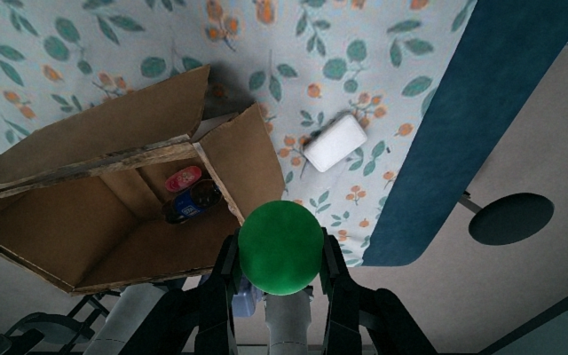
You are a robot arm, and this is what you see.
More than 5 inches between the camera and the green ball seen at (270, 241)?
No
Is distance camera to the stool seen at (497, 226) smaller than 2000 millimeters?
Yes
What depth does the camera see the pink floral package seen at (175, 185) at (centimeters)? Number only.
32.7
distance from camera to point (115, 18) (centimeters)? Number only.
23.7
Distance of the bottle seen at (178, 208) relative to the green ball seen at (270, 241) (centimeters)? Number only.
30.8
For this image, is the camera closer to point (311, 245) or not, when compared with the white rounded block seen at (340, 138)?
Yes
